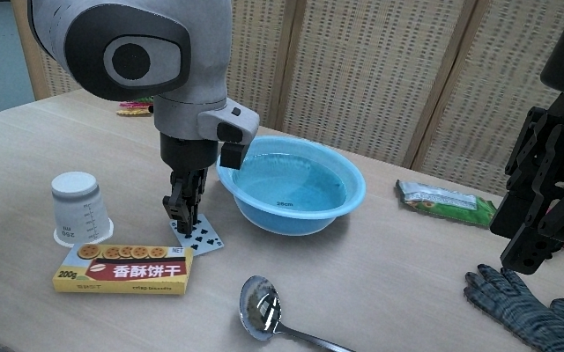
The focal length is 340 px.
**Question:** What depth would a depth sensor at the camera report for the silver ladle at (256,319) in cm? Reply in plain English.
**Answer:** The camera sees the silver ladle at (256,319) at a depth of 40.9 centimeters.

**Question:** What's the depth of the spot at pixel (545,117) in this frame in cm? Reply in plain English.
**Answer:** The distance between the lens and the spot at pixel (545,117) is 23.4 centimeters.

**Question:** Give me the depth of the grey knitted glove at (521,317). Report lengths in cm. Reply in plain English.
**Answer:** Seen from the camera, the grey knitted glove at (521,317) lies at a depth of 47.3 centimeters.

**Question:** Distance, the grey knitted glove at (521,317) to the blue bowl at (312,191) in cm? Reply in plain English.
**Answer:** A string stretched from the grey knitted glove at (521,317) to the blue bowl at (312,191) would measure 35.1 centimeters.

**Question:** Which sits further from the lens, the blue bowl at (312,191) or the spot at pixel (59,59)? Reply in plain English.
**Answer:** Of the pair the spot at pixel (59,59) and the blue bowl at (312,191), the one farther out is the blue bowl at (312,191).

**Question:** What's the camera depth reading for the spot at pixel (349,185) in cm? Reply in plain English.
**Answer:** From where the picture was taken, the spot at pixel (349,185) is about 60.3 centimeters away.

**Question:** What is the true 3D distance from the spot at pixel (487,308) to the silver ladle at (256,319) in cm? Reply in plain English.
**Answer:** The 3D distance between the spot at pixel (487,308) and the silver ladle at (256,319) comes to 33.3 centimeters.

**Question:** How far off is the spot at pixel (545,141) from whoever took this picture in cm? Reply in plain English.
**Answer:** From the lens, the spot at pixel (545,141) is about 23.8 centimeters away.

